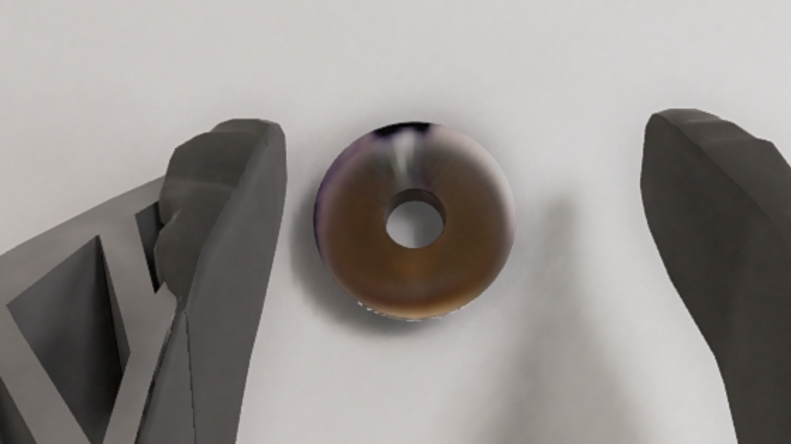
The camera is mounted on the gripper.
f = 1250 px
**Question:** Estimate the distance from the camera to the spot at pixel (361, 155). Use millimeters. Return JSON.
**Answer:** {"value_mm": 131}

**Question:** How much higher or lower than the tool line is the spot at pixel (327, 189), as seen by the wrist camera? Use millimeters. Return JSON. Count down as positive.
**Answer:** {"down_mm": 7}

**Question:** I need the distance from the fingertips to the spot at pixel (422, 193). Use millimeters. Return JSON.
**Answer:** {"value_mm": 16}

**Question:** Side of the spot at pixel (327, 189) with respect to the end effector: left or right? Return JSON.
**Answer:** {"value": "left"}

